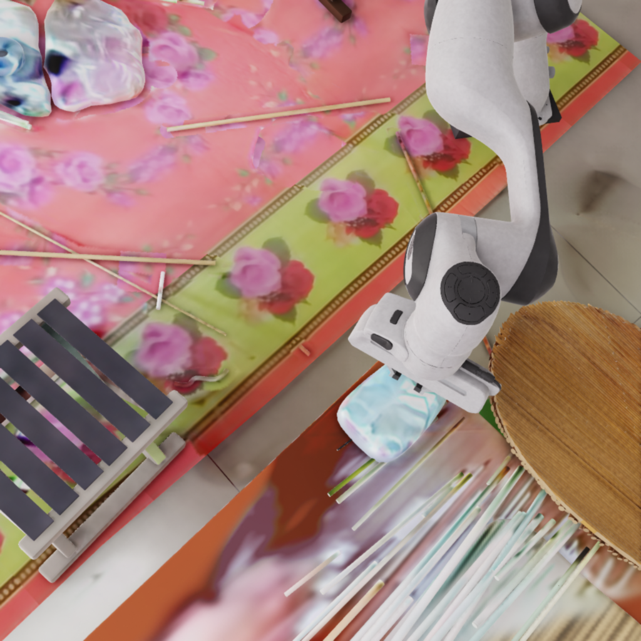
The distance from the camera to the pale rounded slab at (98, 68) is 5.8 ft.
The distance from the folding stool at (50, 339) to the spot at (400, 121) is 2.9 ft.
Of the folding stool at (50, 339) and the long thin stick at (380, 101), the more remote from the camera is the long thin stick.
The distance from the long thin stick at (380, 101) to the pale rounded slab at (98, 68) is 1.8 ft.
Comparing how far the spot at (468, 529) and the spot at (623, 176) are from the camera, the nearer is the spot at (468, 529).
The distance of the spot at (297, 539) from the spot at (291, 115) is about 3.0 ft.
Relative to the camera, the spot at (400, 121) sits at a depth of 6.1 ft.
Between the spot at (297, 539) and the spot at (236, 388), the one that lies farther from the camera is the spot at (236, 388).
